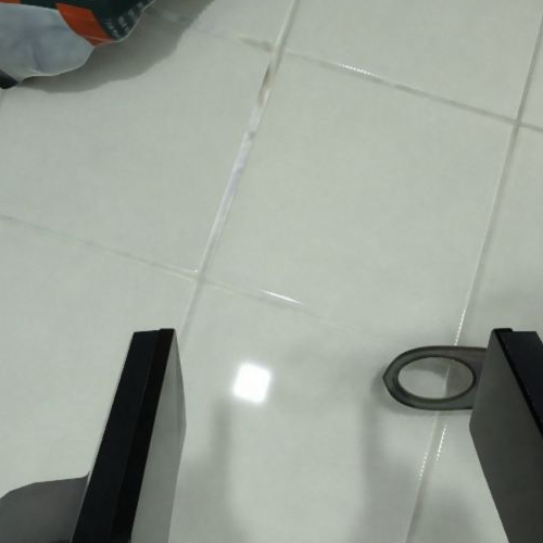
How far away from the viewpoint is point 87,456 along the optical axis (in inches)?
10.46

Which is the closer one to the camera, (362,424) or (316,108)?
(362,424)

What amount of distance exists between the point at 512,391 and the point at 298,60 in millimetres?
242

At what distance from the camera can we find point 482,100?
0.30 meters

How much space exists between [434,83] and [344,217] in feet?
0.25

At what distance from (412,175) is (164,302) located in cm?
12.0

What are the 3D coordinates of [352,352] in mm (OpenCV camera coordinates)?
(33, 33, 277)

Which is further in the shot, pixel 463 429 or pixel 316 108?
pixel 316 108

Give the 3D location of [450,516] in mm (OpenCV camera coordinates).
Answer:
(70, 96, 264)

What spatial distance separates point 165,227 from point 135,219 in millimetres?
13

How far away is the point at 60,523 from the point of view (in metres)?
0.07

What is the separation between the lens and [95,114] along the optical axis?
29.6 cm

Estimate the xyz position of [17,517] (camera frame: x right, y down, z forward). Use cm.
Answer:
(-2.8, 2.7, 7.4)

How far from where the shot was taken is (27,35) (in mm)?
261

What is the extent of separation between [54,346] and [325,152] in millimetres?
141

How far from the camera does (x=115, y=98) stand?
0.30 meters

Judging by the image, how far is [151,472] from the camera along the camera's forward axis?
3.14 inches

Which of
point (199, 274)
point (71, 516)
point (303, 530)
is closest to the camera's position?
point (71, 516)

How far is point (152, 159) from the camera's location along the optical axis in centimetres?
29.2

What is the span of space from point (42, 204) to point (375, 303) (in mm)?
147

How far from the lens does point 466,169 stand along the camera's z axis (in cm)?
29.4

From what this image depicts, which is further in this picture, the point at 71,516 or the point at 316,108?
the point at 316,108

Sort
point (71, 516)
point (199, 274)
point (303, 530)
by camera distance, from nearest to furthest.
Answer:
point (71, 516), point (303, 530), point (199, 274)
